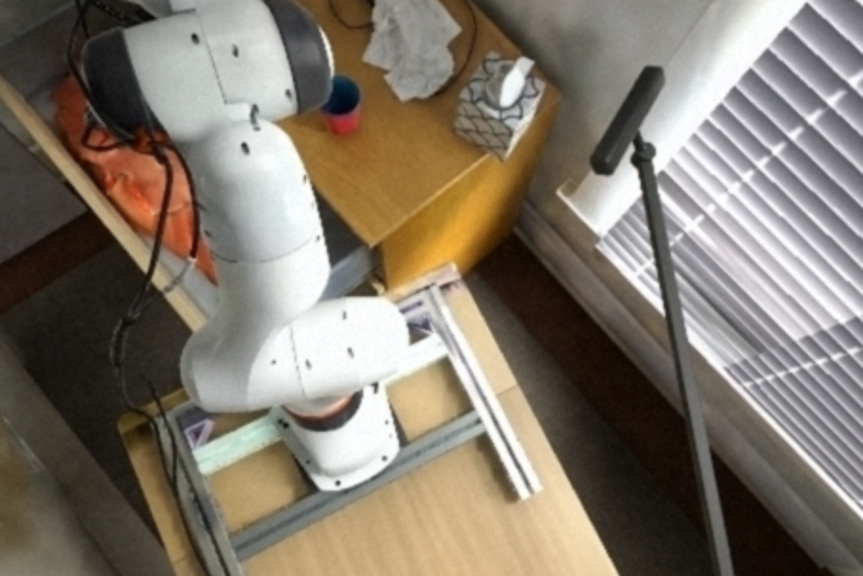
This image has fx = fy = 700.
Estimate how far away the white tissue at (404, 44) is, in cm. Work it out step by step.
Real size: about 15.3 cm
Endpoints: (373, 37), (452, 55)
Apparent size = sqrt((452 - 373)^2 + (55 - 37)^2) = 81 px
Depth = focal length * real size / apparent size = 700 * 15.3 / 81 = 132.2 cm
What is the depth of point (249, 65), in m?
0.61
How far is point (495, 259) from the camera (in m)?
2.04
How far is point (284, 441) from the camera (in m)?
1.14
